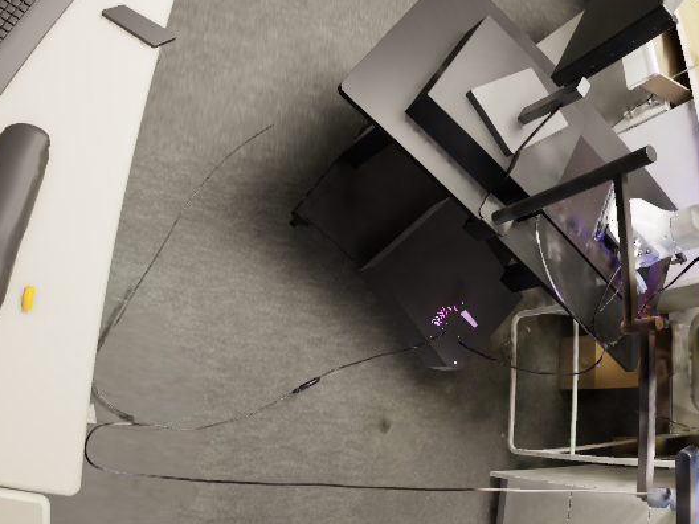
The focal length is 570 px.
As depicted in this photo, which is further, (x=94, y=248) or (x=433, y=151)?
(x=433, y=151)

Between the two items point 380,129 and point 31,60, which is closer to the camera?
point 31,60

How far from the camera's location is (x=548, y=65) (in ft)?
4.888

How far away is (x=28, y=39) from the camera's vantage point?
3.001 feet

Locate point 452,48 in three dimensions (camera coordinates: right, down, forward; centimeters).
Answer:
(26.1, -52.9, 133.9)

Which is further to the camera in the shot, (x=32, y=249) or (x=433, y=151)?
(x=433, y=151)

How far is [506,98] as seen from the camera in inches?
47.83

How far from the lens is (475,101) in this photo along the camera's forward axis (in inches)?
46.48

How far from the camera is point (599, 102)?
2.047 m

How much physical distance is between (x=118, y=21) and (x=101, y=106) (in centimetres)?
18.6

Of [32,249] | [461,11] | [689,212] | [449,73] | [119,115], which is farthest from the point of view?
[461,11]

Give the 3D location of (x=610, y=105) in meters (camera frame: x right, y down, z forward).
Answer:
(1.018, -0.576, 1.986)

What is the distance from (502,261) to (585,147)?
721 mm

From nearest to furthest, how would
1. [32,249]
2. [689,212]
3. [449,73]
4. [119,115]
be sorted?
[32,249]
[119,115]
[449,73]
[689,212]

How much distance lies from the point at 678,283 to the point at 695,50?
83.4cm

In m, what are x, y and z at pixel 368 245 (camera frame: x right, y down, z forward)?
(0.063, -0.054, 1.877)

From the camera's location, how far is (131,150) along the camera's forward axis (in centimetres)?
99.4

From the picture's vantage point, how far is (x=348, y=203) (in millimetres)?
1873

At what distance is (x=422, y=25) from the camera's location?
131.2cm

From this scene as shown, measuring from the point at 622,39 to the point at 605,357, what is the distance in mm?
1575

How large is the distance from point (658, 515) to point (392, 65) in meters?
1.402

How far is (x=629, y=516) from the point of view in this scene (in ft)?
4.673

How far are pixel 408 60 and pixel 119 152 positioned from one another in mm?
693
